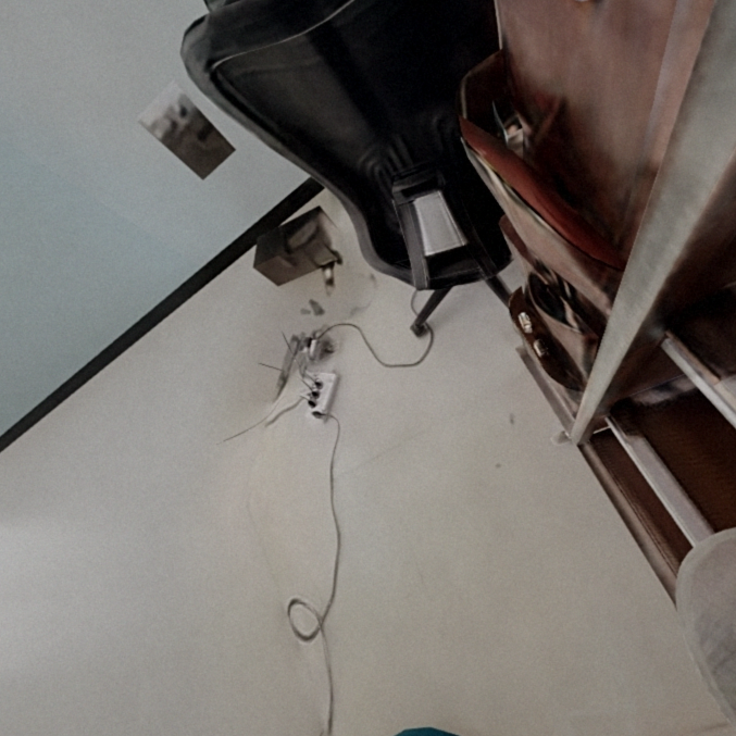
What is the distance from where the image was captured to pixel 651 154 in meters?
0.16

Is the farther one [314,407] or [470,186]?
[314,407]

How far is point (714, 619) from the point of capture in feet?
0.49

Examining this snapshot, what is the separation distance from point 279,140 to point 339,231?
124.7 cm

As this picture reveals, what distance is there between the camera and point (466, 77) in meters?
0.28

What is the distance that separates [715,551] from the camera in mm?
162

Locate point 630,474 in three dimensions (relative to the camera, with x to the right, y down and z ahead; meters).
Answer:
(0.591, 0.234, 0.657)

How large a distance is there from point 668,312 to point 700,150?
5.04 inches

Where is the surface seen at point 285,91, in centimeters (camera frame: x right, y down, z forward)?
(-13.4, -46.8, 50.7)

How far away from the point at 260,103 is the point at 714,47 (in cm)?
64.6

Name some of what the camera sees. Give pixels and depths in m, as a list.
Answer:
- dark brown box [300, 248]: 1.594 m
- white power strip [321, 399]: 1.373 m

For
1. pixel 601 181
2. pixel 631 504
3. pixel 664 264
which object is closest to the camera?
pixel 664 264

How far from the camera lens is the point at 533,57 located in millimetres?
226

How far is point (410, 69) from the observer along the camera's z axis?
1.488 feet

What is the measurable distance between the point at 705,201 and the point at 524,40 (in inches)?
8.99

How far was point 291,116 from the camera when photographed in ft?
1.80

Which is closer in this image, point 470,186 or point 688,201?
point 688,201

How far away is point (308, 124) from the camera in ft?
1.84
